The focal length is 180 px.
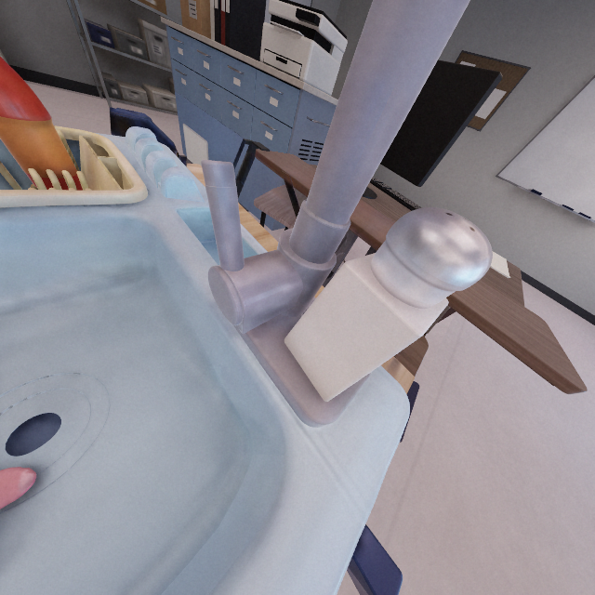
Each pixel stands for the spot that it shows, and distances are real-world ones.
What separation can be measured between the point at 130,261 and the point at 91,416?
0.12m

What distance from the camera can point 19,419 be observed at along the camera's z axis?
9.7 cm

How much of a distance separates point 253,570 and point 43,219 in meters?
0.21

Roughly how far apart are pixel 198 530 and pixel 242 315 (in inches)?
4.59

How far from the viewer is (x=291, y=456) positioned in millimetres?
77

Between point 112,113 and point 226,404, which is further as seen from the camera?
point 112,113

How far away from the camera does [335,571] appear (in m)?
0.06

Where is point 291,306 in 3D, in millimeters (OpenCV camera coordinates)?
(-3, 5, 96)

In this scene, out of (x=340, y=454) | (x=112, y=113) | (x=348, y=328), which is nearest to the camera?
(x=348, y=328)

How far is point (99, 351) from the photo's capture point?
123 mm

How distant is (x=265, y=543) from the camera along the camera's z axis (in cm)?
6.1

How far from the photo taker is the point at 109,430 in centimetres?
10.2

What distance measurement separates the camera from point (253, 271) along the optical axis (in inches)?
2.71

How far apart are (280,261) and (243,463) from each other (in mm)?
123

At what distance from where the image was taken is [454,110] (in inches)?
23.92

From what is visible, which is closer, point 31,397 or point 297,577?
point 297,577

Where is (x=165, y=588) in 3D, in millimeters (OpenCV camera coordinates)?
(-55, 122, 76)
